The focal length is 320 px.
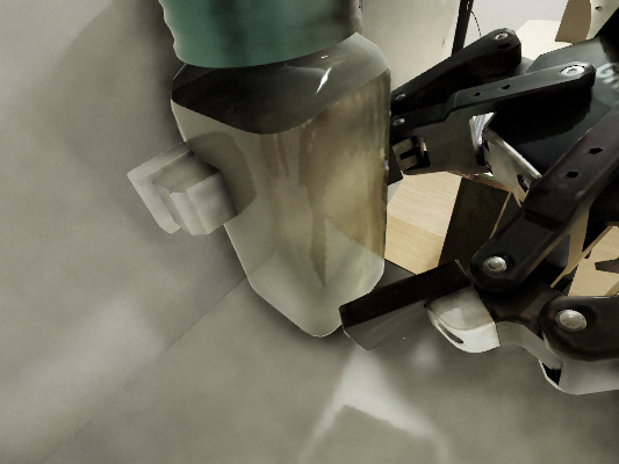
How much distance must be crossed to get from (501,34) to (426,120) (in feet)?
0.187

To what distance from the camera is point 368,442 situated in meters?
0.102

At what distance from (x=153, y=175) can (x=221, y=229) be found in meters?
0.043

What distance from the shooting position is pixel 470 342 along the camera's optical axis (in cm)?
8.4

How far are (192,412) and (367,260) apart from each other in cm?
8.3

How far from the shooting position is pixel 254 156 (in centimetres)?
7.1

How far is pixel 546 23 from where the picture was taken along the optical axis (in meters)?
1.350

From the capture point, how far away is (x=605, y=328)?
62 mm

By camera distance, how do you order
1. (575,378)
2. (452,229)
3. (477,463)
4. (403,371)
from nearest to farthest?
1. (575,378)
2. (477,463)
3. (403,371)
4. (452,229)

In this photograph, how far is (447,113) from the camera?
11.9cm

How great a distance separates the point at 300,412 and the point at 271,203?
0.076 meters

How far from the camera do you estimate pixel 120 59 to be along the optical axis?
7.9 cm

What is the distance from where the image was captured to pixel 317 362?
0.122 meters

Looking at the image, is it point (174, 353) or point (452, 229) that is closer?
point (174, 353)

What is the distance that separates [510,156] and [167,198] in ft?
0.346

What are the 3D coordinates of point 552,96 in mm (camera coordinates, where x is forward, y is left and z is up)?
(103, -78, 44)

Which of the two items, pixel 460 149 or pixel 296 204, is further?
pixel 460 149

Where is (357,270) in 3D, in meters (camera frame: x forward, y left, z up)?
(0.117, -0.017, -0.014)

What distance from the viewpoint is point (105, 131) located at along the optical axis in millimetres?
83

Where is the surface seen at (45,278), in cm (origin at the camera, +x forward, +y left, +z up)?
(8.7, 7.0, -1.2)

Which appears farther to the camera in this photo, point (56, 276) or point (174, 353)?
point (174, 353)

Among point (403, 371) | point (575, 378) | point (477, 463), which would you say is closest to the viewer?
point (575, 378)

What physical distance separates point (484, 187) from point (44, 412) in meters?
0.871
